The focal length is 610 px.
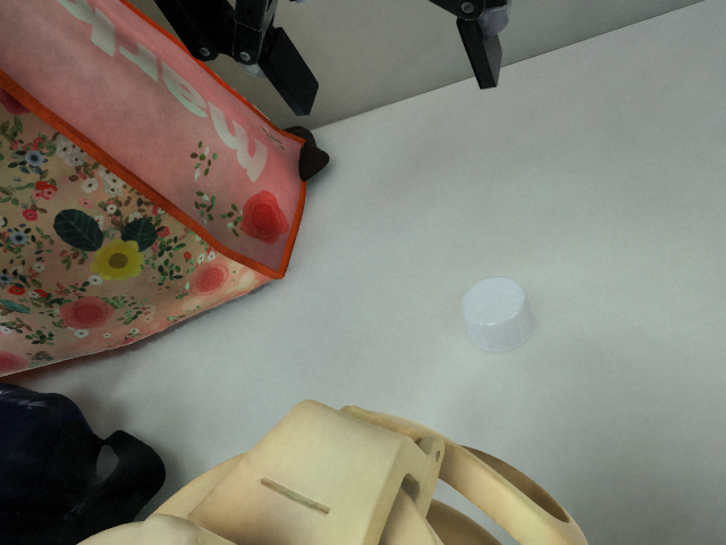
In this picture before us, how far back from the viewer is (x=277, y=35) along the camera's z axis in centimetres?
27.3

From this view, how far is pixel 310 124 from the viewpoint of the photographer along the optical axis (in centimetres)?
72.0

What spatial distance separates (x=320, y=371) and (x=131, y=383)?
0.179m

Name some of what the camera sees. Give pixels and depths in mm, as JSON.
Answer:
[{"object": "black cloth", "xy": [58, 505], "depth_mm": 393}]

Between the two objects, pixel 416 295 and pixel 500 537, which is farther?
pixel 416 295

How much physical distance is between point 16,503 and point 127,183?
22.2cm

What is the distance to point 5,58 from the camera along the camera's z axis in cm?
36.3

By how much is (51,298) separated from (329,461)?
42.5 centimetres

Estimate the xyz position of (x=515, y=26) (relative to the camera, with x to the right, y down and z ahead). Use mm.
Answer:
(161, -259, 637)

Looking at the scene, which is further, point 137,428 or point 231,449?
point 137,428

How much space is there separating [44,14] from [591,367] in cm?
40.1

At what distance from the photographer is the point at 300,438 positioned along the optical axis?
0.105 m

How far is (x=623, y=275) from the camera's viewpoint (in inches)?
16.07

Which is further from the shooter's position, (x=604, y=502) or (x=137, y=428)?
(x=137, y=428)

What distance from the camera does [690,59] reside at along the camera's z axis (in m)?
0.549

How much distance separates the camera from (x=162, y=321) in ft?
1.711

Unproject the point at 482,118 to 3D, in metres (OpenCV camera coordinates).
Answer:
(0.119, -0.153, 0.603)

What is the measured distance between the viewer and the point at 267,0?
9.07 inches
